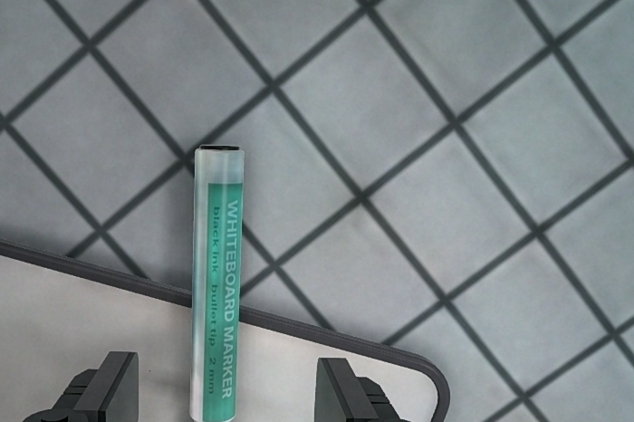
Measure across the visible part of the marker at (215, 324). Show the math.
True size ≈ 1.5 cm
Endpoints: (191, 324), (238, 325)
Size in the image = √((238 - 191)² + (325 - 324)²) = 47 px
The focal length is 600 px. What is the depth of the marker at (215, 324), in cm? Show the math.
Depth = focal length × true size / size in the image = 600 × 1.5 / 47 = 19.1 cm
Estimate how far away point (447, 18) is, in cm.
18.8
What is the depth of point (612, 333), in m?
0.209
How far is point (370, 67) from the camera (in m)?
0.192
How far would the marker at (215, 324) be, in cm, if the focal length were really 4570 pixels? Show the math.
Depth = focal length × true size / size in the image = 4570 × 1.5 / 47 = 145.9 cm
